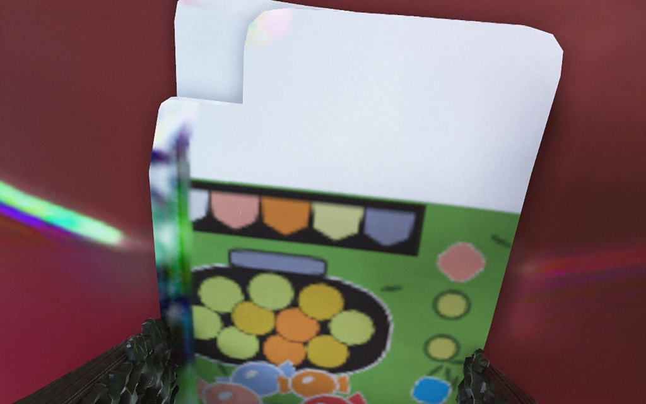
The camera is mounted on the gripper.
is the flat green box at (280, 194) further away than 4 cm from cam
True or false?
true
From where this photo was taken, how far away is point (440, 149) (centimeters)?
7.1 cm
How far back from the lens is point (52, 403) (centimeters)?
6.0 cm
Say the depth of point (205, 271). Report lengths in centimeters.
8.3 cm
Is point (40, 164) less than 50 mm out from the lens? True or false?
false
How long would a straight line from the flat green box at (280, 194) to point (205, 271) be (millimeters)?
21 mm
